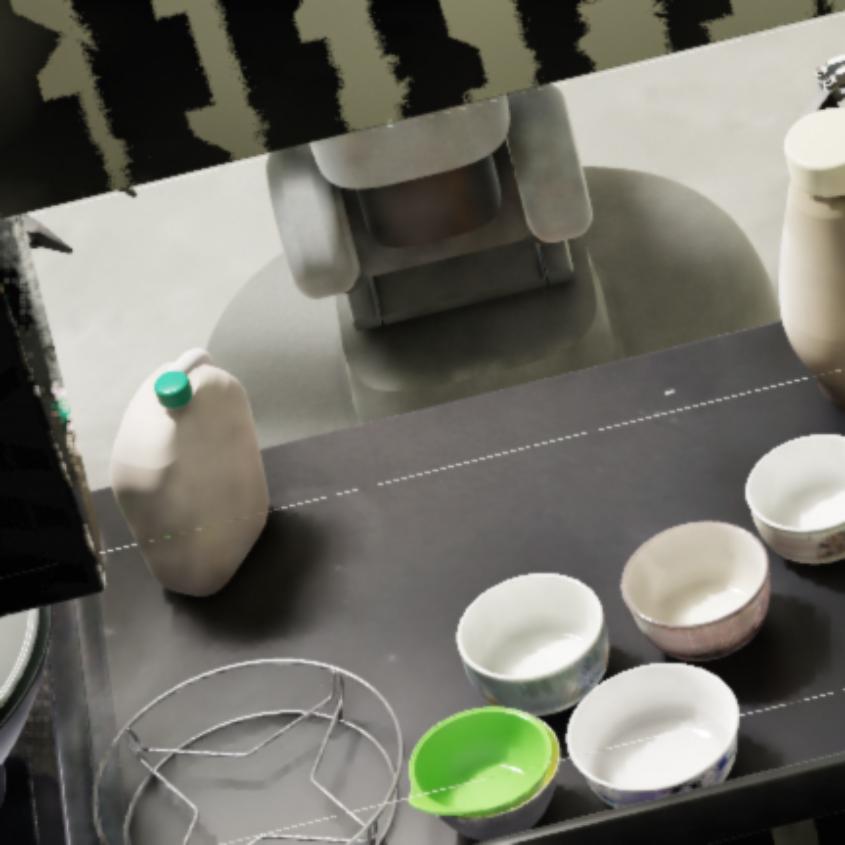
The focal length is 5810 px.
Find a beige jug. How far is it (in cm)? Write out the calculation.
Position in the image: (182, 411)
Edge pixels: (160, 366), (217, 590)
Size in the image = sqrt((217 - 160)^2 + (590 - 366)^2) = 231 px
Actual size ≈ 18.5 cm
Depth = focal length * actual size / size in the image = 5810 * 18.5 / 231 = 465.3 cm
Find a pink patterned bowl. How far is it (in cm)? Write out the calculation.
Position in the image: (679, 609)
Edge pixels: (622, 591), (768, 591)
Size in the image = 768 - 622 = 146 px
Actual size ≈ 11.2 cm
Depth = focal length * actual size / size in the image = 5810 * 11.2 / 146 = 445.7 cm
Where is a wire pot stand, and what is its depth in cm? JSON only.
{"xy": [370, 840], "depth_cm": 428.5}
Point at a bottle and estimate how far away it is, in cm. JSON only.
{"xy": [832, 317], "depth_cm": 447.1}
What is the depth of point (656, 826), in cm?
423.6
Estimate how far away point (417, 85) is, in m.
3.760
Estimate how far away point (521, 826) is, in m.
4.265
